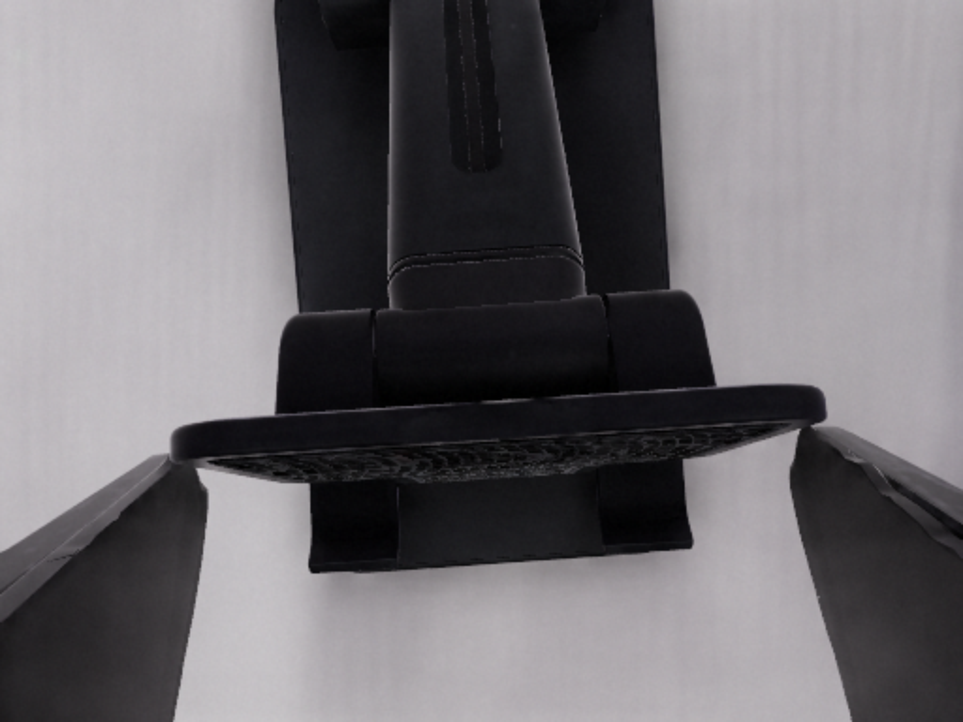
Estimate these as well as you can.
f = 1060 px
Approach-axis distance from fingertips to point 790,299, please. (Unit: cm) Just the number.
5.5

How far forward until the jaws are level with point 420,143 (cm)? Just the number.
3.0

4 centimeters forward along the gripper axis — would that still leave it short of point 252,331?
yes

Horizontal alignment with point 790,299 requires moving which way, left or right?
right

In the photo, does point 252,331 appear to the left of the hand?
yes

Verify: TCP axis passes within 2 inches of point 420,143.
yes

